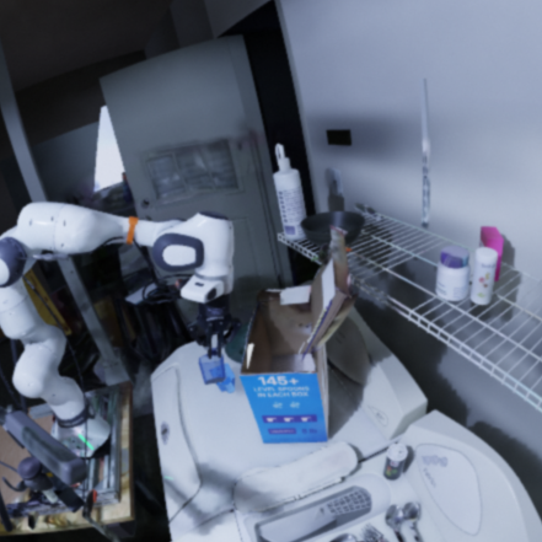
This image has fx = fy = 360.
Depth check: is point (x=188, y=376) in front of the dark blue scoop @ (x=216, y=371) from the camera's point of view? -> No
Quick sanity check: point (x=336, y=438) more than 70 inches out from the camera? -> No
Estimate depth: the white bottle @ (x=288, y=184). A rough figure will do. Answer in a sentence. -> Relative to the camera, the white bottle @ (x=288, y=184) sits at a depth of 41 inches.
